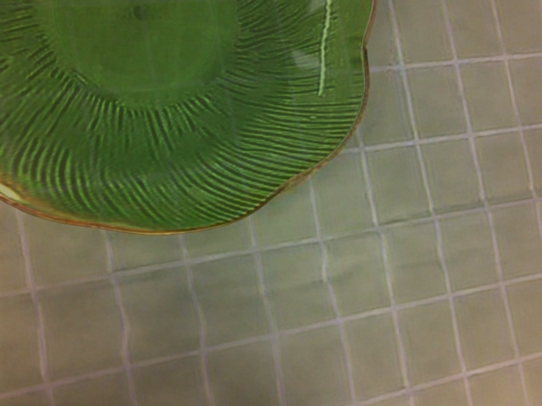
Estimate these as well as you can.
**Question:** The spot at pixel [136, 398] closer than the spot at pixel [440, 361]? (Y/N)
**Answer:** Y.

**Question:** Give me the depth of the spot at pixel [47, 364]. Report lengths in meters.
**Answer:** 0.302 metres.

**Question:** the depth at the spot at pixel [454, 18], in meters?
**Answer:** 0.388 metres.

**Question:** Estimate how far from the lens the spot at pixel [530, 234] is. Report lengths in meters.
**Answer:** 0.388 metres.

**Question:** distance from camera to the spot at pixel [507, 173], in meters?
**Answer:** 0.388 metres.

